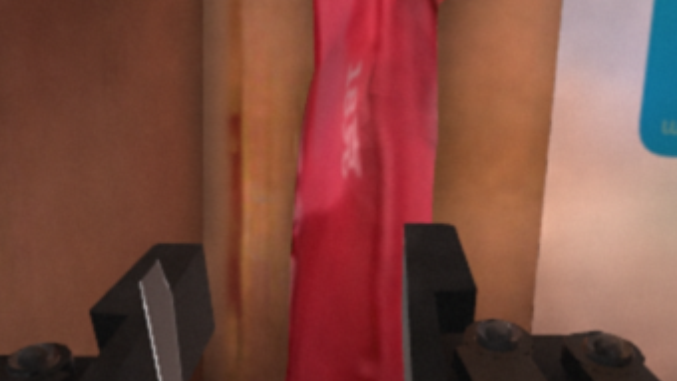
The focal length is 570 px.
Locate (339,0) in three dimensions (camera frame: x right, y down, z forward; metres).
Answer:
(0.001, -0.047, 0.149)

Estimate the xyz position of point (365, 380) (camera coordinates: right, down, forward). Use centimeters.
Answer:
(0.7, 4.9, 14.3)

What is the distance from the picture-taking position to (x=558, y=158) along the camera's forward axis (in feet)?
0.51

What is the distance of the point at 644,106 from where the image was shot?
15.2cm

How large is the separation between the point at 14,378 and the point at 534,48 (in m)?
0.15

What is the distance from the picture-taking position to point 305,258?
15.6cm

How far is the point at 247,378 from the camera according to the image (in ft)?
0.59

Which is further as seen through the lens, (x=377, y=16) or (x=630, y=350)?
(x=377, y=16)

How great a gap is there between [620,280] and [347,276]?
8.0 centimetres

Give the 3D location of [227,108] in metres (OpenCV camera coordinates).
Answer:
(-0.032, -0.024, 0.177)

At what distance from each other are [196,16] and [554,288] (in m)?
0.13

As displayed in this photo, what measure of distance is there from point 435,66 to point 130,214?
0.268ft

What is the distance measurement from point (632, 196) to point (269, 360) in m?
0.12

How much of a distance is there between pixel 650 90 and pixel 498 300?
72mm

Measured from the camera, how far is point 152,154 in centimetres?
15.0

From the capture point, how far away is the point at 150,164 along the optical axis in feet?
0.49

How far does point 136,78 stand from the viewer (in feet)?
0.47

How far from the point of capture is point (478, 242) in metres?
0.17

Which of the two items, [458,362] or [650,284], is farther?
[650,284]

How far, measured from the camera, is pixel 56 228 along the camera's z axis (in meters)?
0.12
